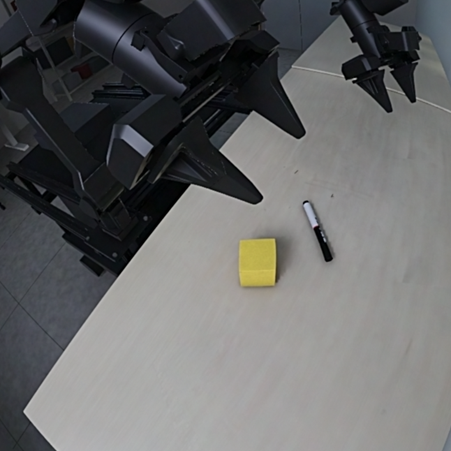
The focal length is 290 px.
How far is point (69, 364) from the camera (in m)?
0.493
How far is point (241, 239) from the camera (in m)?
0.556
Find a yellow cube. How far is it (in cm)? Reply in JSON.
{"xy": [262, 272], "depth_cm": 45.2}
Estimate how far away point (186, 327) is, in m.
0.485
